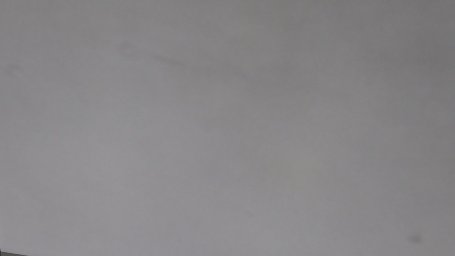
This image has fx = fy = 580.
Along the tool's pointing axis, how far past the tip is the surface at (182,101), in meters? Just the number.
0.129
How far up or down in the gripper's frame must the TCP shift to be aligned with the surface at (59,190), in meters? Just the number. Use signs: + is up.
-0.062
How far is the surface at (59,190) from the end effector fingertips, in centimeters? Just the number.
20.2
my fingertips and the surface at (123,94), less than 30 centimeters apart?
yes
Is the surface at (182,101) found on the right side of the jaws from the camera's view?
no
